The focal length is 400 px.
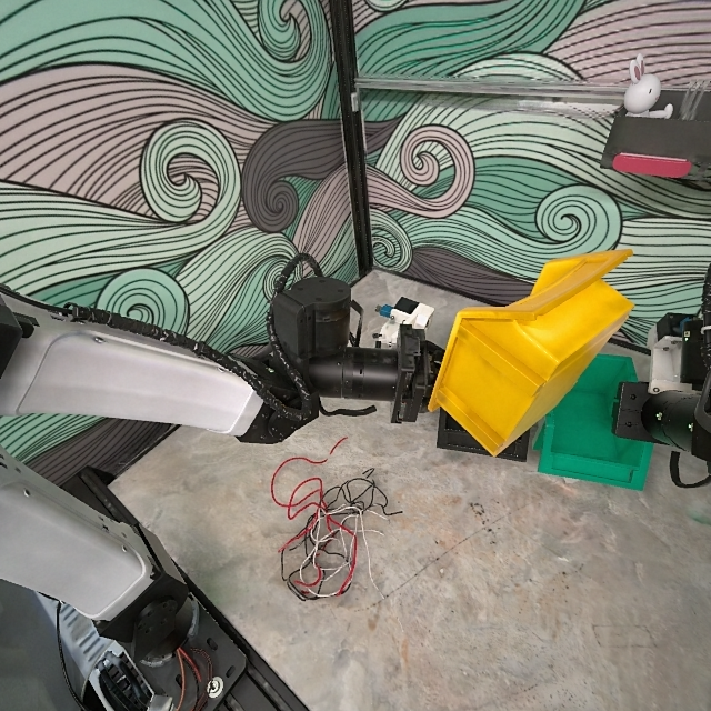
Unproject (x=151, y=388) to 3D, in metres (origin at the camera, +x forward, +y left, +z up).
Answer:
(0.268, 0.138, -0.022)

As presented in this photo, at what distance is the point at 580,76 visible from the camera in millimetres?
561

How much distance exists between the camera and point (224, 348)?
774 millimetres

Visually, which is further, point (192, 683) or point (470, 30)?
point (470, 30)

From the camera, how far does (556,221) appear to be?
70.1 cm

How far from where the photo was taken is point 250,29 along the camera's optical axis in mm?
589

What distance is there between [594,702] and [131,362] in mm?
510

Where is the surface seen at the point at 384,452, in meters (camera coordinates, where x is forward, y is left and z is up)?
(0.599, -0.044, -0.147)

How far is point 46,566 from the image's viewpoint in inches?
10.74

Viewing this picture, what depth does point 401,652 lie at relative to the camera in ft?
1.382

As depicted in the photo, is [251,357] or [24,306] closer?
[24,306]

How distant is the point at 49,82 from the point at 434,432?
64.9cm

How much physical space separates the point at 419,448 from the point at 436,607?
0.684 feet

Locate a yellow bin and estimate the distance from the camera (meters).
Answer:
(480, 388), 0.339 meters

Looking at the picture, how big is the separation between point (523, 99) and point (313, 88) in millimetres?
361

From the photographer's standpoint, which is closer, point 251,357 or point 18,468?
point 18,468

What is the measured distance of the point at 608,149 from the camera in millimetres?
468

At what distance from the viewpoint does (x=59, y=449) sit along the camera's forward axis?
590mm
